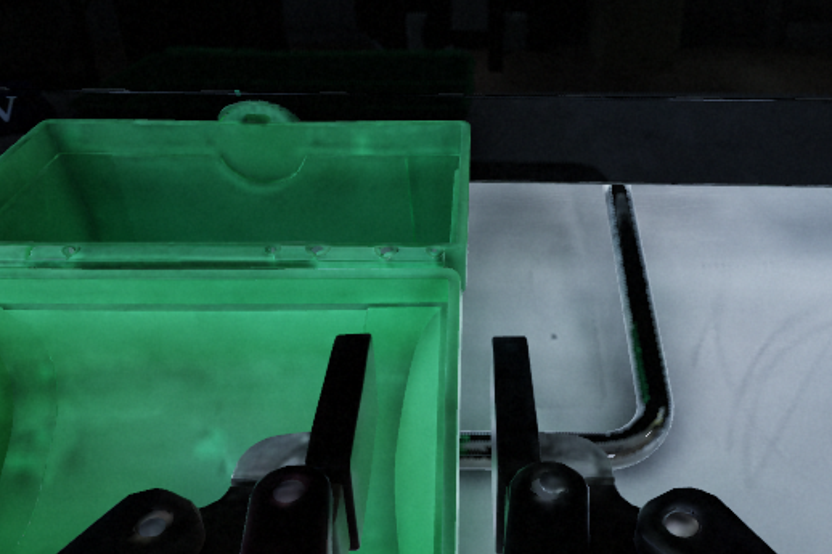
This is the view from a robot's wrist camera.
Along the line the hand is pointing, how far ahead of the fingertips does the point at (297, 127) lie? 11.2 cm
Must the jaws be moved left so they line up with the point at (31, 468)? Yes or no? yes
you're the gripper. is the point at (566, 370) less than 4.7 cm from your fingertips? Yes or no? no
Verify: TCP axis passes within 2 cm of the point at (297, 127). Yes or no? no
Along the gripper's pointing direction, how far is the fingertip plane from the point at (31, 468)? 1.8 cm
